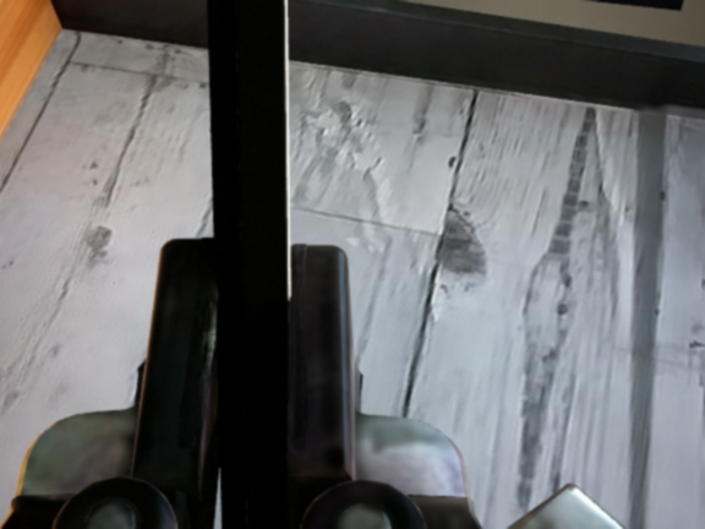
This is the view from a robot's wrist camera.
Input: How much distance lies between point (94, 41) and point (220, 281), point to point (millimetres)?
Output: 425 millimeters
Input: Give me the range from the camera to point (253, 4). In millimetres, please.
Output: 104 millimeters
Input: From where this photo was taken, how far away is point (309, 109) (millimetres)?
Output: 468 millimeters
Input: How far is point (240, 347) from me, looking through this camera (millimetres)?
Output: 115 millimeters
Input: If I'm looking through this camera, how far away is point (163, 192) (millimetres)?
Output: 442 millimeters
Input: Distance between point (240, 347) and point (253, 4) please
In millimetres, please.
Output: 42 millimeters
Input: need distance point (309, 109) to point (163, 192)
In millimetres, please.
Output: 87 millimeters
